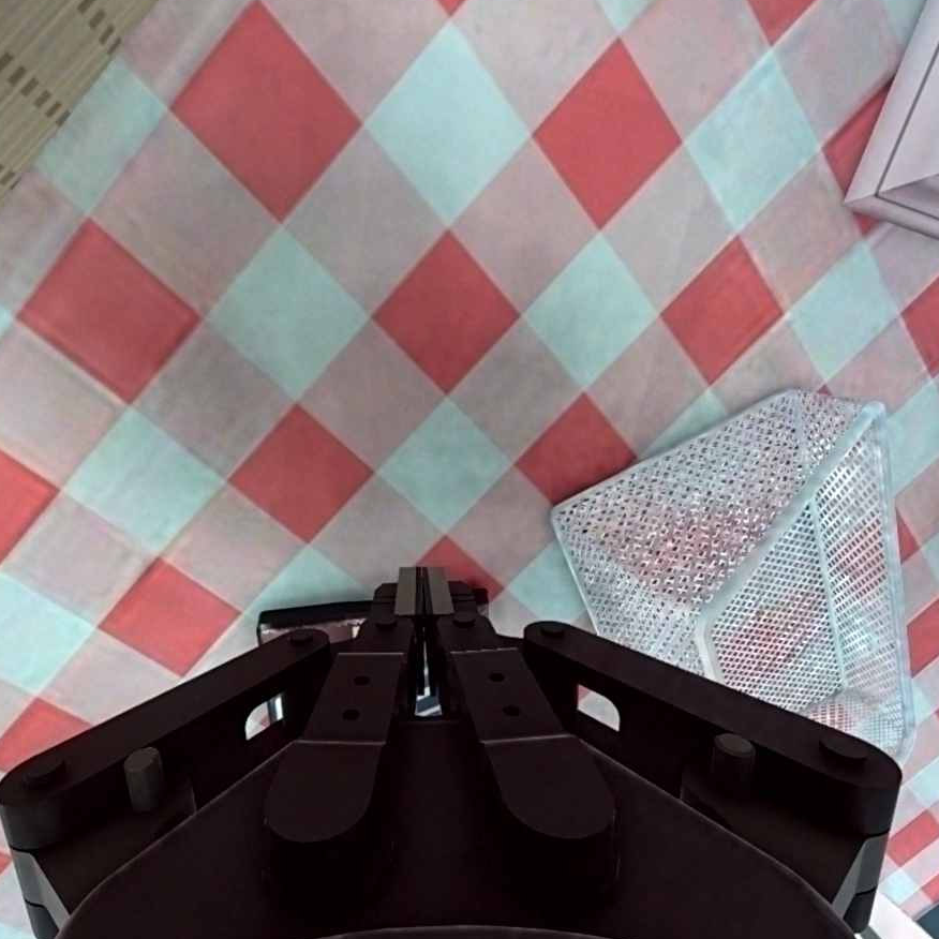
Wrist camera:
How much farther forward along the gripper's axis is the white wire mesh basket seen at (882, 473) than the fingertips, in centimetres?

6.2

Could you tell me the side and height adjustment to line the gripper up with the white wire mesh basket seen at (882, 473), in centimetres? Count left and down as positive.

-18.2, -3.0

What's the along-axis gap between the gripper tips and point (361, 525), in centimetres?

5.9

